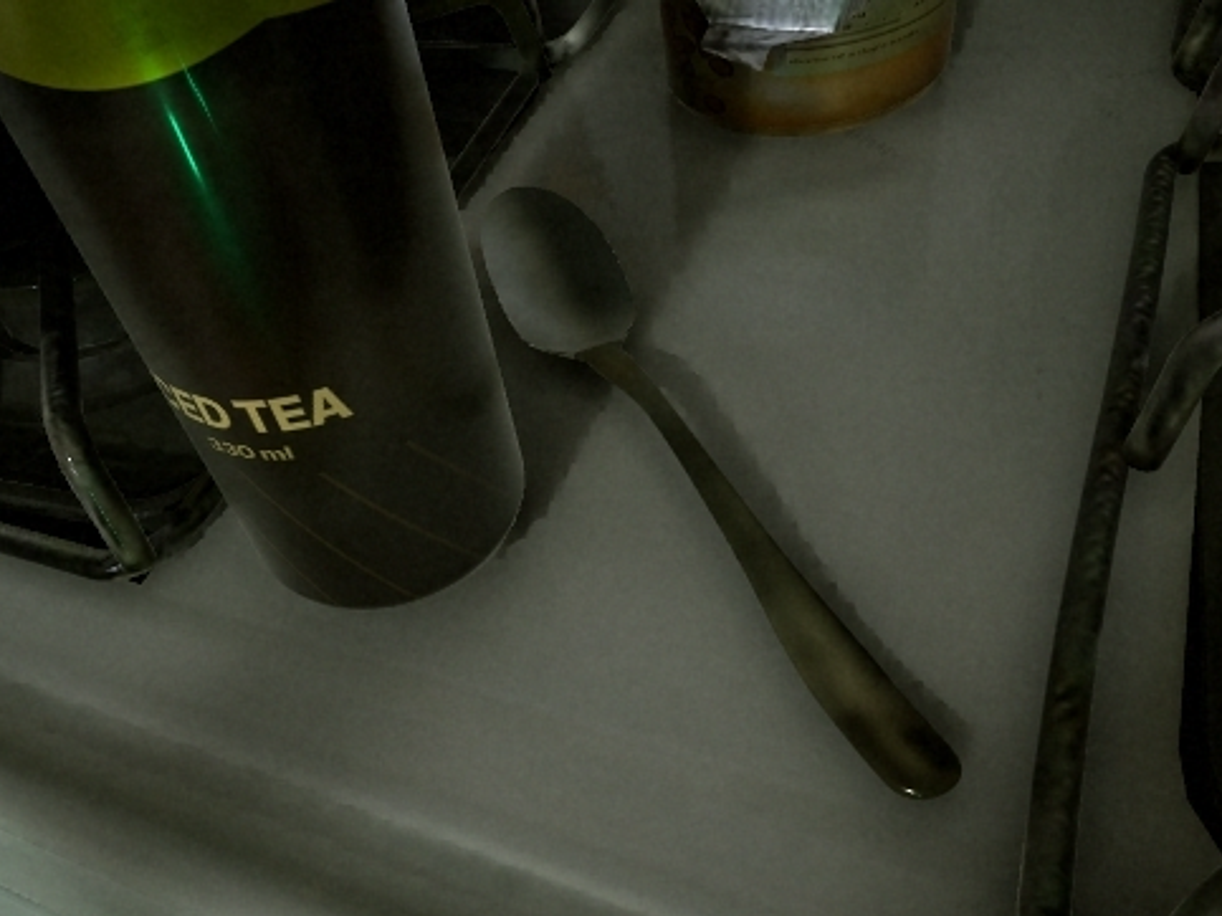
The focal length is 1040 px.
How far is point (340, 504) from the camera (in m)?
0.171
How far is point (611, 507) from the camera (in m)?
0.210
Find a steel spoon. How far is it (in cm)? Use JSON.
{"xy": [567, 307], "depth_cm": 24.9}
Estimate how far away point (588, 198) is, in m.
0.286
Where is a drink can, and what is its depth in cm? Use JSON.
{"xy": [218, 234], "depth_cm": 13.2}
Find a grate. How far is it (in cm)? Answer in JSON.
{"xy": [97, 565], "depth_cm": 21.7}
